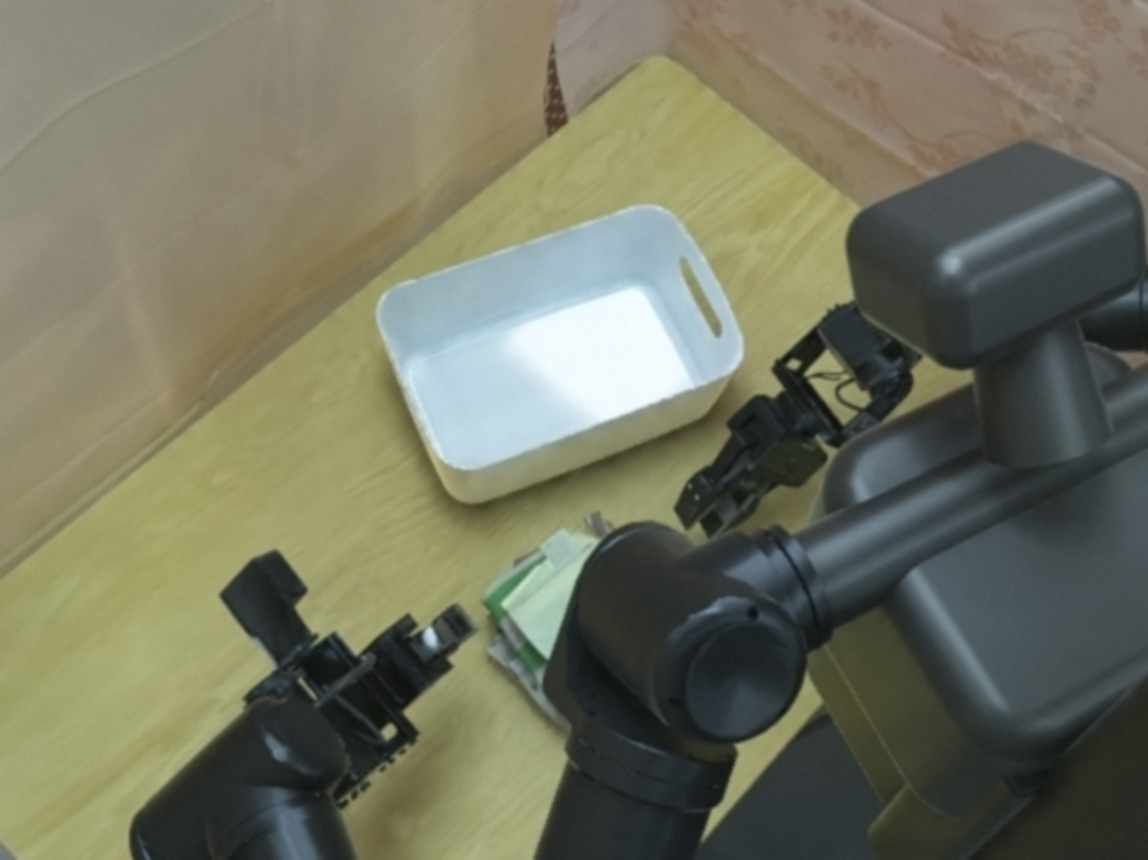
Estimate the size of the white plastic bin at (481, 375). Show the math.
Physical size ≈ 31.7 cm
Edge pixels: (407, 406), (720, 289)
Size in the image = √((720 - 407)² + (406 - 289)²) = 334 px
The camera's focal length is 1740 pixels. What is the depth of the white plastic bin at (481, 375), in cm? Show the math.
Depth = focal length · physical size / size in the image = 1740 · 31.7 / 334 = 165.1 cm
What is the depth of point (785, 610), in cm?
91.9
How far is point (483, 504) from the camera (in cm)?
161.5
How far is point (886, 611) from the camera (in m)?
1.00
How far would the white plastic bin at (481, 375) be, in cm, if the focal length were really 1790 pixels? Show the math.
Depth = focal length · physical size / size in the image = 1790 · 31.7 / 334 = 169.9 cm
